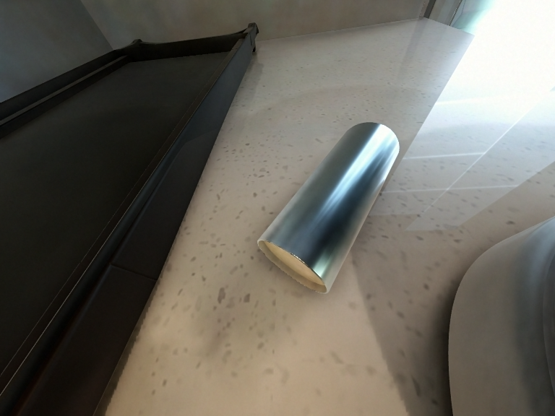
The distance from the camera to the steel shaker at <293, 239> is 5.4 centimetres.
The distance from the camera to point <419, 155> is 11.3 centimetres.
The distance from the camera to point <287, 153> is 12.9 centimetres.
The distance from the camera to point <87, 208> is 9.4 centimetres.
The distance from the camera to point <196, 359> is 6.4 centimetres.
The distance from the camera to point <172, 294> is 7.8 centimetres.
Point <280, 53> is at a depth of 28.4 centimetres.
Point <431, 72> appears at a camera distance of 18.1 centimetres.
